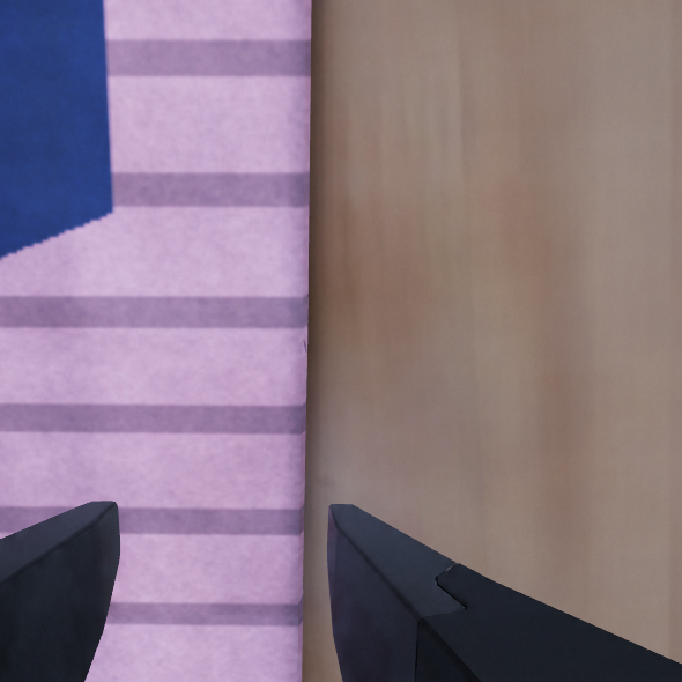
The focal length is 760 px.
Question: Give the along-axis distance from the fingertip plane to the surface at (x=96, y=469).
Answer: 1.7 in

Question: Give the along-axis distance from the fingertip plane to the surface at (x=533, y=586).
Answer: 2.0 in

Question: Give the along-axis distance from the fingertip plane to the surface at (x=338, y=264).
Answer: 2.0 in

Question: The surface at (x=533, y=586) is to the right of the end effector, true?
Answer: yes

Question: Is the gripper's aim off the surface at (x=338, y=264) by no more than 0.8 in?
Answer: no

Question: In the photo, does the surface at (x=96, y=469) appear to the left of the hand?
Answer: yes

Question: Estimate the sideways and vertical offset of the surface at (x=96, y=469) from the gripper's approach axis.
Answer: 1.3 in to the left, then 0.6 in down

